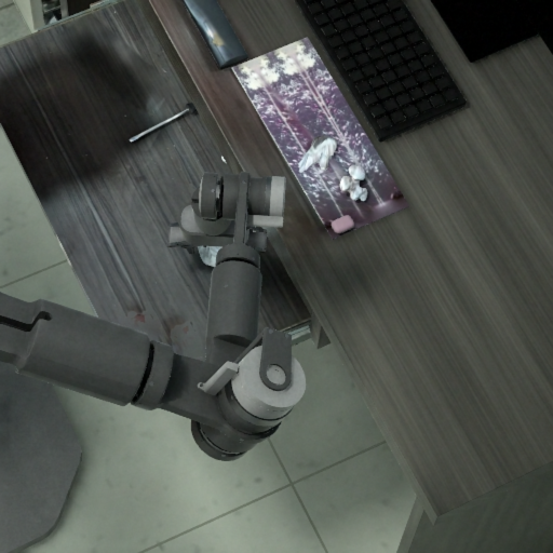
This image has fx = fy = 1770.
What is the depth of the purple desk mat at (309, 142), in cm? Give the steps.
Physical span ≈ 12.1 cm
Edge pixels: (284, 158), (355, 116)
Apparent span = √((355 - 284)² + (158 - 116)²) = 82 px
Distance = focal length × physical span / apparent span = 1770 × 12.1 / 82 = 261.2 cm
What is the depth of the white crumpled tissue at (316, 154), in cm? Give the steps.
Physical span ≈ 3.2 cm
Edge pixels: (309, 149), (328, 161)
Apparent span = √((328 - 309)² + (161 - 149)²) = 22 px
Distance = focal length × physical span / apparent span = 1770 × 3.2 / 22 = 257.5 cm
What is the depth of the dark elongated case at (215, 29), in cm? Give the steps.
Physical span ≈ 4.4 cm
Edge pixels: (202, 37), (228, 22)
Apparent span = √((228 - 202)² + (37 - 22)²) = 30 px
Distance = focal length × physical span / apparent span = 1770 × 4.4 / 30 = 259.6 cm
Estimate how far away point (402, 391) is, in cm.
230.6
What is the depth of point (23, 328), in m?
1.847
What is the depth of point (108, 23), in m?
2.664
